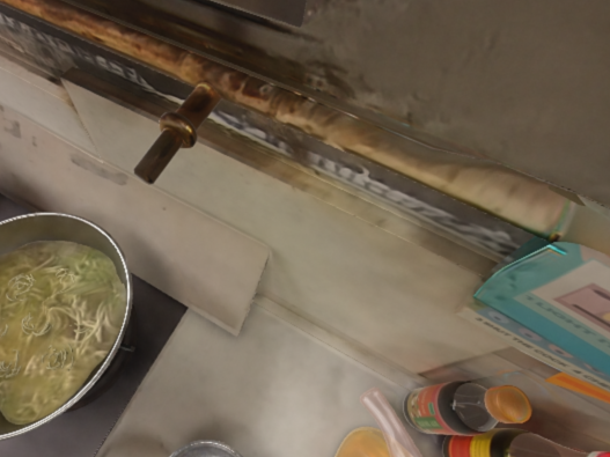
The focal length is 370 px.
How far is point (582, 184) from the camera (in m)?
0.236
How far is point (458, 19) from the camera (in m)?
0.201
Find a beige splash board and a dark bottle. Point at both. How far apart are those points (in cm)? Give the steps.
Beige splash board: pixel (63, 175), depth ≈ 63.9 cm
Dark bottle: pixel (450, 400), depth ≈ 47.1 cm
Difference across the image ≈ 65.3 cm
Depth difference = 63.9 − 47.1 = 16.8 cm
Distance = √(difference across the image² + depth difference²) = √(65.3² + 16.8²) = 67.4 cm
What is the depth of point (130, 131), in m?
0.450
